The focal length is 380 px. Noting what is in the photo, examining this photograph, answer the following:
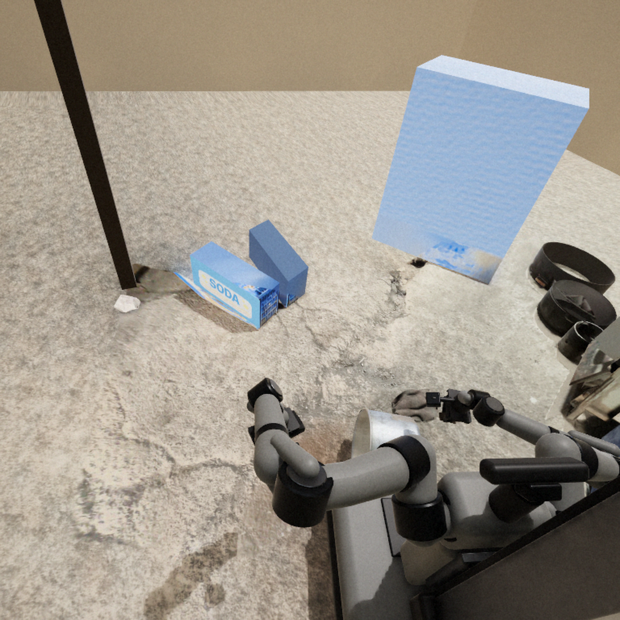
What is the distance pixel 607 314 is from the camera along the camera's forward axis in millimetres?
2011

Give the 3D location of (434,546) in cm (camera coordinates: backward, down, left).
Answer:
(-80.7, 50.1, -26.4)

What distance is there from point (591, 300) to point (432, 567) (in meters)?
1.897

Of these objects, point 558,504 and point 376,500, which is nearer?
point 558,504

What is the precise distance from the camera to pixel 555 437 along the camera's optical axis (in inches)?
31.30

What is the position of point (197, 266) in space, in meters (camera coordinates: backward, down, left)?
(-1.874, -0.212, 0.553)

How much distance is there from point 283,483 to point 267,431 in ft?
0.414

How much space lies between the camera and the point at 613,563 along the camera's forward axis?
1.450 ft

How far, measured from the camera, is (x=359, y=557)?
1.006 m

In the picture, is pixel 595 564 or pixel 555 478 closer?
pixel 595 564

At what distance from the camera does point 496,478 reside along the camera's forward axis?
612 mm

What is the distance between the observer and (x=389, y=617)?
921 mm

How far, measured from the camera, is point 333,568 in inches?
42.00

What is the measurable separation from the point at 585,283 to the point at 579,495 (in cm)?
175.3

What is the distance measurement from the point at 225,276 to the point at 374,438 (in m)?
0.996

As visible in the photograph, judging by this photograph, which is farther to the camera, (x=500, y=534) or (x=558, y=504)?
(x=558, y=504)

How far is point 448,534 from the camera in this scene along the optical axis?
28.17 inches
